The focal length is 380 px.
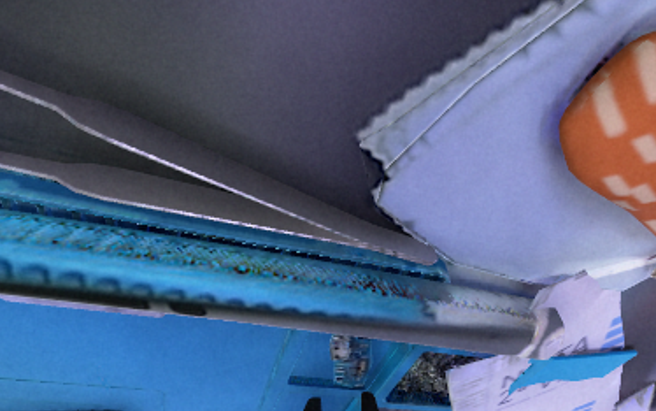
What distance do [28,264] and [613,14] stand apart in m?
0.115

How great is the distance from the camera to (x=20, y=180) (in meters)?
0.086

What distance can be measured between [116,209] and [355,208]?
0.053 metres

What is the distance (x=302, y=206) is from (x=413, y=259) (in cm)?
3.1

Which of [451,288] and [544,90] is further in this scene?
[451,288]

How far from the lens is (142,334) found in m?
0.122

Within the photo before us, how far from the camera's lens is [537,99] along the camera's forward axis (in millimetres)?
71

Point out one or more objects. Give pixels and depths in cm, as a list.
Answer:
- grey tweezers [300, 215]: 8.3 cm

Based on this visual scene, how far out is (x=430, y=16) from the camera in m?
0.066

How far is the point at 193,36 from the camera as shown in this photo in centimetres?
6.9

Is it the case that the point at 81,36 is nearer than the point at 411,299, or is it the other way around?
the point at 81,36

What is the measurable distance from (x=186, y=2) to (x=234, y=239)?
1.91 inches

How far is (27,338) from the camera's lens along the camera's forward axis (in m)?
0.122

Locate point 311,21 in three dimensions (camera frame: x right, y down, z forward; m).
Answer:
(-0.003, -0.031, 0.067)

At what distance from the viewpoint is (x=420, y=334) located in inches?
3.73

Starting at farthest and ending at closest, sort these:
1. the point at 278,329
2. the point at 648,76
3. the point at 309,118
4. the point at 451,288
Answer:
1. the point at 278,329
2. the point at 451,288
3. the point at 309,118
4. the point at 648,76

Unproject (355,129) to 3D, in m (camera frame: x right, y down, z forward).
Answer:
(0.006, -0.016, 0.080)

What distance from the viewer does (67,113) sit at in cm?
6.9
